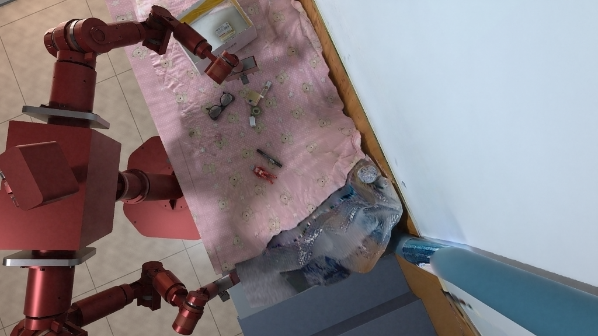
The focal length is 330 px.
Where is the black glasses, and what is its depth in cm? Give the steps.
Pixel: (216, 113)
Endpoints: (209, 116), (231, 93)
Size in the image = sqrt((231 - 209)^2 + (116 - 93)^2) = 32 px
True size ≈ 14.5 cm
Distance = focal length * true size / size in the image = 330 * 14.5 / 32 = 149.5 cm
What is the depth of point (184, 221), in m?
1.791
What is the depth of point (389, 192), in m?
1.275
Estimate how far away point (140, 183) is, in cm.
130.3
